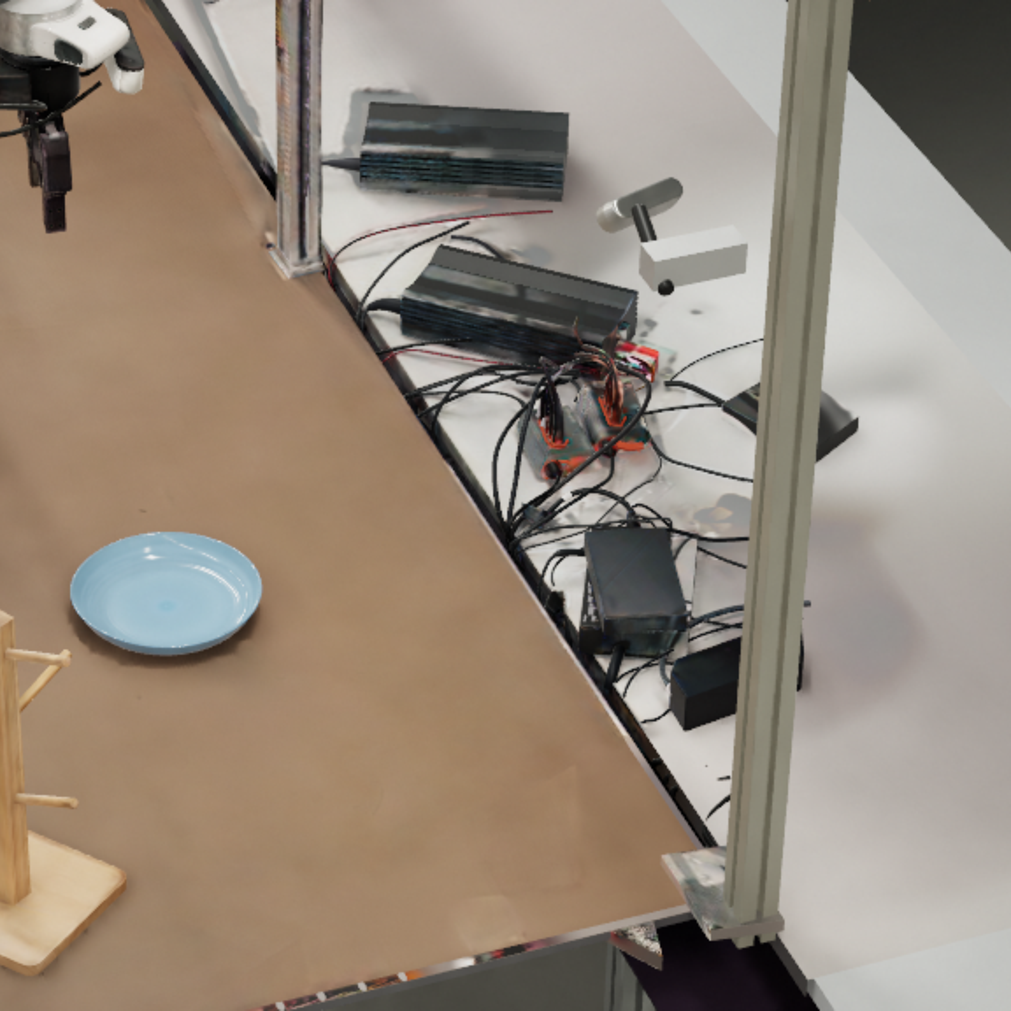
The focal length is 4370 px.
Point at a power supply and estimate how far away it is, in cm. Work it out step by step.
Location: (427, 167)
Edge pixels: (361, 145), (566, 157)
Apparent size = √((566 - 361)² + (157 - 145)²) = 205 px
Actual size ≈ 24.2 cm
Distance = focal length × actual size / apparent size = 4370 × 24.2 / 205 = 515.9 cm
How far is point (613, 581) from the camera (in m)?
4.466
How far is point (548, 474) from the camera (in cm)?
468.3
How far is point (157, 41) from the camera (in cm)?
545.4
